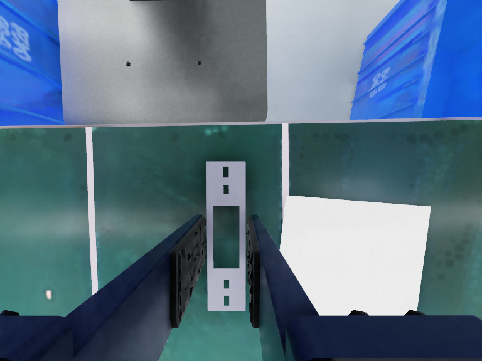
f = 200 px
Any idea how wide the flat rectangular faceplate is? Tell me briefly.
The breadth of the flat rectangular faceplate is about 2.1 centimetres.
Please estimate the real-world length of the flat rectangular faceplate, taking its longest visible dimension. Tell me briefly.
The span of the flat rectangular faceplate along its longest direction is 8.4 centimetres.
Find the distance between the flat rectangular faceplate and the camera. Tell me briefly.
The camera sees the flat rectangular faceplate at a depth of 11.2 centimetres.
